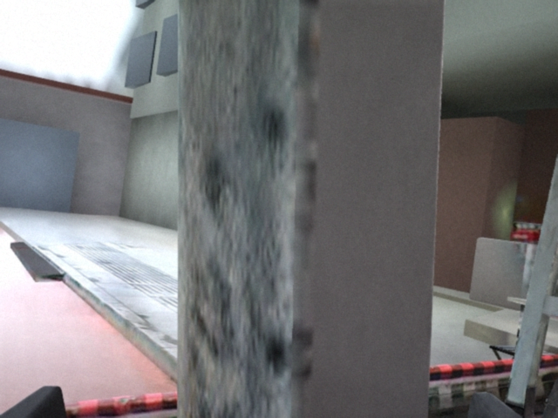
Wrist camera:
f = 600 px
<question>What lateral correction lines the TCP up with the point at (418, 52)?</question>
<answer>Best guess: 2.2 cm right.</answer>
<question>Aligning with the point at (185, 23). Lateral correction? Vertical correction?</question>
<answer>About 1.2 cm left and 6.5 cm up.</answer>
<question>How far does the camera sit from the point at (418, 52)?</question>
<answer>Somewhere near 8.3 cm.</answer>
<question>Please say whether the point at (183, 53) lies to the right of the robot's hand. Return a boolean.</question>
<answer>False</answer>
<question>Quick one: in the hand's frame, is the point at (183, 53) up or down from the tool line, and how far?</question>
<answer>It's 6.1 cm up.</answer>
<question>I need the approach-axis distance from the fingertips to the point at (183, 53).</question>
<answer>About 1.1 cm along the axis.</answer>
